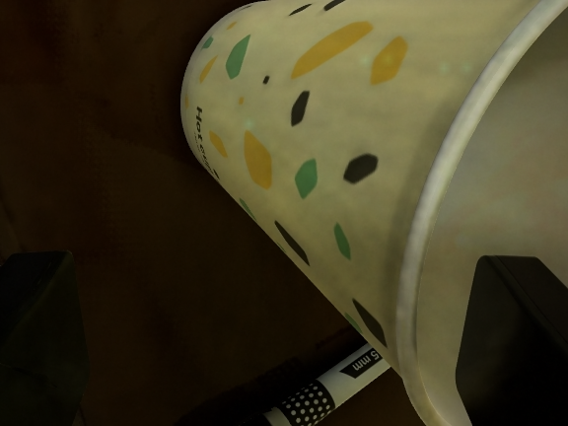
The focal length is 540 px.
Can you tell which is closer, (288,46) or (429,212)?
(429,212)

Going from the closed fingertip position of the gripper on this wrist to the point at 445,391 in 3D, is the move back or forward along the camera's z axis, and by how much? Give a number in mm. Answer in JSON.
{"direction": "forward", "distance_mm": 35}

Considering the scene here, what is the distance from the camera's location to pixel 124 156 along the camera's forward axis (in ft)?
0.52

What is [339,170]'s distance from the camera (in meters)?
0.09

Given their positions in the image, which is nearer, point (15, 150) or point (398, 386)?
point (15, 150)

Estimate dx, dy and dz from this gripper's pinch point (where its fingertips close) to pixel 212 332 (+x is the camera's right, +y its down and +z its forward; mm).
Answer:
(-26, 32, 127)

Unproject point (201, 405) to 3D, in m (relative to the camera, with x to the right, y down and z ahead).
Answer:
(-0.033, 0.077, 0.214)

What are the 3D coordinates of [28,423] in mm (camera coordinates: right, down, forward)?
(-25, 21, 52)

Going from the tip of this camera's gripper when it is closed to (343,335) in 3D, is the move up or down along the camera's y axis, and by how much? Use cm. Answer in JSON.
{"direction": "down", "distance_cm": 4.2}

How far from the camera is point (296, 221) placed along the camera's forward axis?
0.10 meters

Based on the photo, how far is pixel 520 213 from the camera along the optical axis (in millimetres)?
144

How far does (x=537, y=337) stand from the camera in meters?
0.05

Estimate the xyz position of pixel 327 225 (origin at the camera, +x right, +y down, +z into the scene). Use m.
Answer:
(0.007, 0.002, 0.092)

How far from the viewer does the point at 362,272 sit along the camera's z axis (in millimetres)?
85

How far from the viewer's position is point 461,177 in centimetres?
15.7

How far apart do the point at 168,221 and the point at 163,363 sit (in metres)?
0.06

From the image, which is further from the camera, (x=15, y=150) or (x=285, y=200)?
(x=15, y=150)

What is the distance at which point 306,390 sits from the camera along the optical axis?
9.22 inches

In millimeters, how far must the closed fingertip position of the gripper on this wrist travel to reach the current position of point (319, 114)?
37

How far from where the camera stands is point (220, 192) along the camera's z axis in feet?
0.60

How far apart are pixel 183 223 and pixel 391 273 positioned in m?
0.11

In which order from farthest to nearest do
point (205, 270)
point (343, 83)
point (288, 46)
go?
point (205, 270)
point (288, 46)
point (343, 83)

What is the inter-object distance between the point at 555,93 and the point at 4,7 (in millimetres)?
134

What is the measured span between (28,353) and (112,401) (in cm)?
15.3

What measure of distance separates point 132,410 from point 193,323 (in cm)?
3.9

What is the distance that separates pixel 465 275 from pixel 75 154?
0.367ft

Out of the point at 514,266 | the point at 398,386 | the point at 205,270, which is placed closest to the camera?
the point at 514,266
